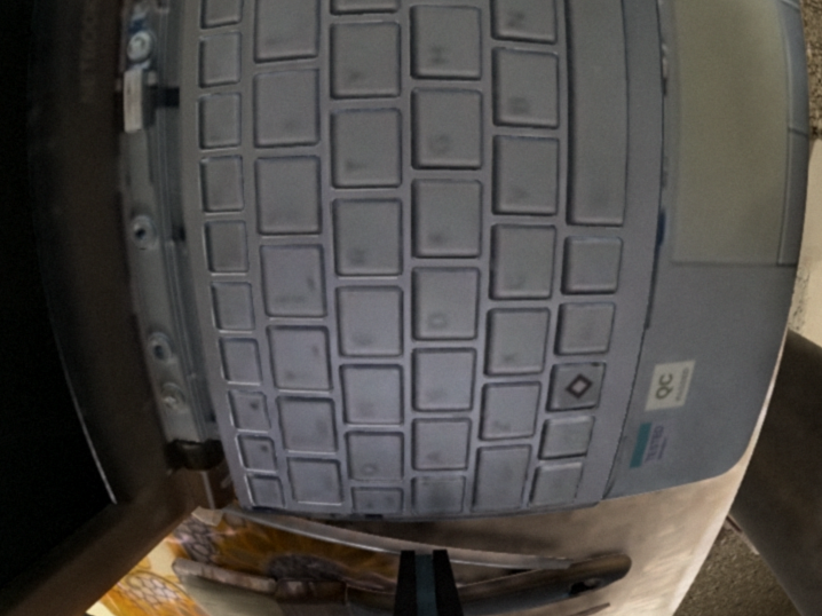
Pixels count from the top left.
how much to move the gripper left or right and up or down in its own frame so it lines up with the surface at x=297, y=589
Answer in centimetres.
left 5.1 centimetres, then down 4.0 centimetres

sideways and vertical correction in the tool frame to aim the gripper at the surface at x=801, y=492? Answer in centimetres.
right 23.5 centimetres, then down 4.0 centimetres

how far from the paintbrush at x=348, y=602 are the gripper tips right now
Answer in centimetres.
6.0 centimetres

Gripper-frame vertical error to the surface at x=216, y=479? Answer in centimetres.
up 3.4 centimetres

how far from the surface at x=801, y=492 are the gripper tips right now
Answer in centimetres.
24.3 centimetres

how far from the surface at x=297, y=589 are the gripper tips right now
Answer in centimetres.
7.2 centimetres

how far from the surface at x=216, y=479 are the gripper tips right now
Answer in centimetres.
7.1 centimetres

